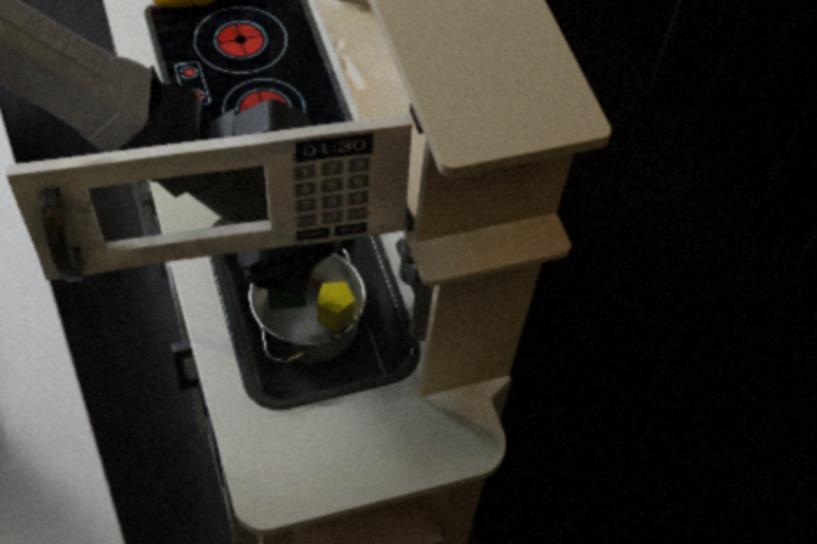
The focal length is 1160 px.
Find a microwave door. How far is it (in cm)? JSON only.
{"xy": [170, 209], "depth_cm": 85.1}
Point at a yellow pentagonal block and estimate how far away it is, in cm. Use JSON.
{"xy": [329, 317], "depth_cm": 122.6}
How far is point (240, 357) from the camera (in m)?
1.149
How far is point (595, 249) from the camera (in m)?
1.945
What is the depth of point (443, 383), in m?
1.135
